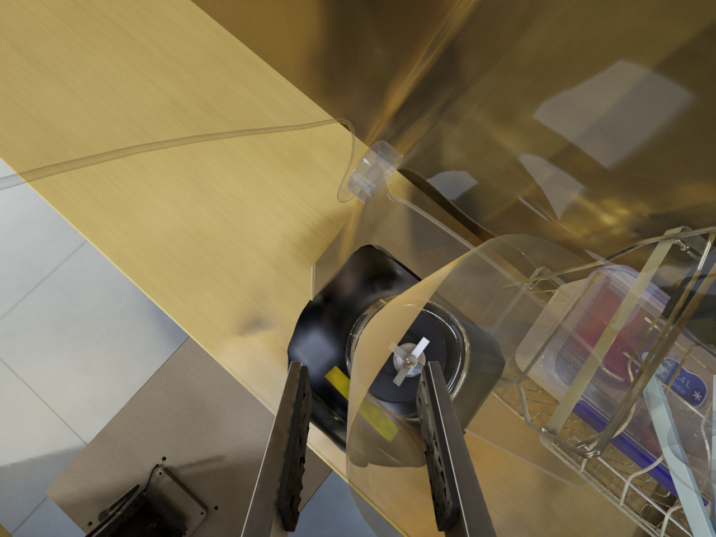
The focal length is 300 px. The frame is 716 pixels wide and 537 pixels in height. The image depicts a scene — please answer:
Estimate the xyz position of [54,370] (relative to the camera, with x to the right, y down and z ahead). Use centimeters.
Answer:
(-112.8, 37.8, 112.2)

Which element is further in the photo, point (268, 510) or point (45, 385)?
point (45, 385)

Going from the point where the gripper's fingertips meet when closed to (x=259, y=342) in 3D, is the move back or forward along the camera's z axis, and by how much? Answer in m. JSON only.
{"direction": "forward", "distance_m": 0.386}

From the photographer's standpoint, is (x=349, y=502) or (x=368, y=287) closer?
(x=368, y=287)

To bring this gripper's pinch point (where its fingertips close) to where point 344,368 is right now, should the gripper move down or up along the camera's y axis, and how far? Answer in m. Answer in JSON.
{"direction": "down", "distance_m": 0.063}

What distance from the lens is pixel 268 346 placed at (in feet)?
1.664

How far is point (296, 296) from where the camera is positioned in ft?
1.717

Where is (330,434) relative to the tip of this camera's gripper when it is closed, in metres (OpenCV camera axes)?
(-0.033, 0.138, 0.213)

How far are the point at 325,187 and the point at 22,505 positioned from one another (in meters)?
1.551

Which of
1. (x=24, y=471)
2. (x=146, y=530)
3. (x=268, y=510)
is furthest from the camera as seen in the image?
(x=24, y=471)

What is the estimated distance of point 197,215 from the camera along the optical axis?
537 mm

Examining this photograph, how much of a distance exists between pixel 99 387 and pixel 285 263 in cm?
111.6

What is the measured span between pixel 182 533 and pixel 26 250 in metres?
1.221

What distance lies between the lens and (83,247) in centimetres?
120.0

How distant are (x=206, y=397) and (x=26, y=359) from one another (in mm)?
868

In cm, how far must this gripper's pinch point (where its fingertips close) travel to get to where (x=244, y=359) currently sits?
43.9

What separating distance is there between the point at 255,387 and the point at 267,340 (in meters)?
0.076

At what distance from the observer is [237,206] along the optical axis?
543 millimetres

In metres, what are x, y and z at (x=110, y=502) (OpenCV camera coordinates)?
(-0.636, 0.600, 0.776)

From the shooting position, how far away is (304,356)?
32.9 centimetres

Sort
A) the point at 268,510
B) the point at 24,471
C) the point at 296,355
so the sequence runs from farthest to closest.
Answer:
the point at 24,471 → the point at 296,355 → the point at 268,510

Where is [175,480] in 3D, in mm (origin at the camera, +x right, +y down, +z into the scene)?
(-472, 551, 783)

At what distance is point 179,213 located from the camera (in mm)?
536

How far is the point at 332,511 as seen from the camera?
1096 mm

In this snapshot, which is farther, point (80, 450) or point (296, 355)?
point (80, 450)

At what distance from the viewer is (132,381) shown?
113.1cm

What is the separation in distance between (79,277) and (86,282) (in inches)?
1.40
